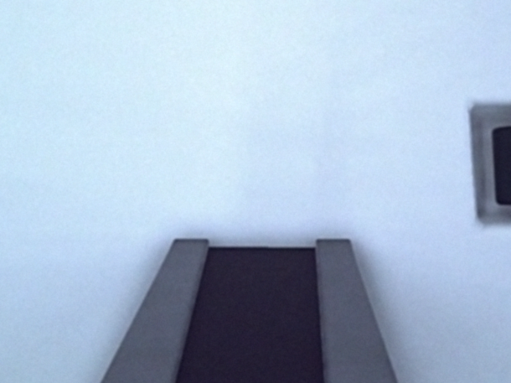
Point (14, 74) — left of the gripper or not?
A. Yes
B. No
A. Yes

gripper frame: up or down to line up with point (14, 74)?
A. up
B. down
A. up

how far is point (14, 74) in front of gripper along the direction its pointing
1.1 cm

